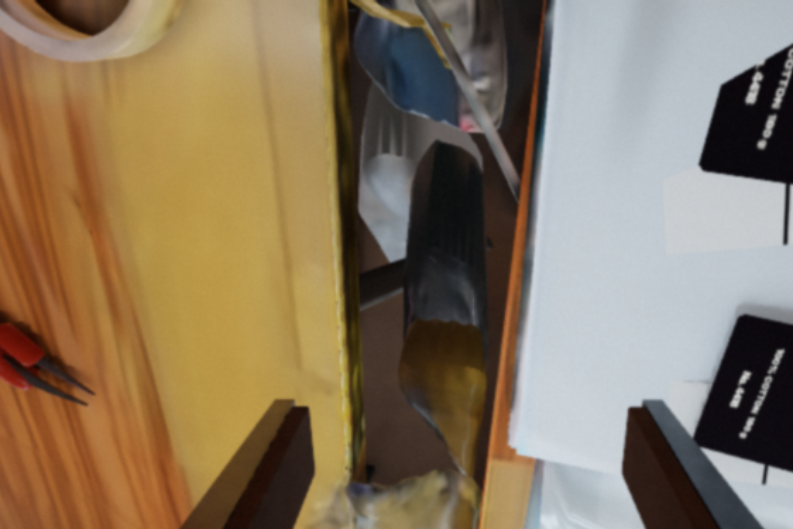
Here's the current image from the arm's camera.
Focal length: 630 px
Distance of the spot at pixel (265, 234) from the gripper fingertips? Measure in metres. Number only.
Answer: 0.161
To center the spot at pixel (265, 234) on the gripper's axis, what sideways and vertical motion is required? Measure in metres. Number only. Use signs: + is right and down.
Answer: [-0.079, -0.011]
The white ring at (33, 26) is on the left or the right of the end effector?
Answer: left
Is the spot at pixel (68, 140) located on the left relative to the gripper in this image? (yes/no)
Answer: yes
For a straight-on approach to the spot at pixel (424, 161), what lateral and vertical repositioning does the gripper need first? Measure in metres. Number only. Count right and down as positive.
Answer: [-0.031, -0.015]
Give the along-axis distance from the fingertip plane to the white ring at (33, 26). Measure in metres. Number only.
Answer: 0.133
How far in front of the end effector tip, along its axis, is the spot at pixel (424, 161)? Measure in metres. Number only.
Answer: 0.411
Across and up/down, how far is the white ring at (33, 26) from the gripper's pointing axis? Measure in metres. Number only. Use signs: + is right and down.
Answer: [-0.148, -0.085]
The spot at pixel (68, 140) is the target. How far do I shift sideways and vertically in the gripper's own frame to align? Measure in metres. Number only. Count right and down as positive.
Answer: [-0.158, -0.046]
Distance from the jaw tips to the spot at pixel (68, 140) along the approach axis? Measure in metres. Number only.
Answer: 0.155
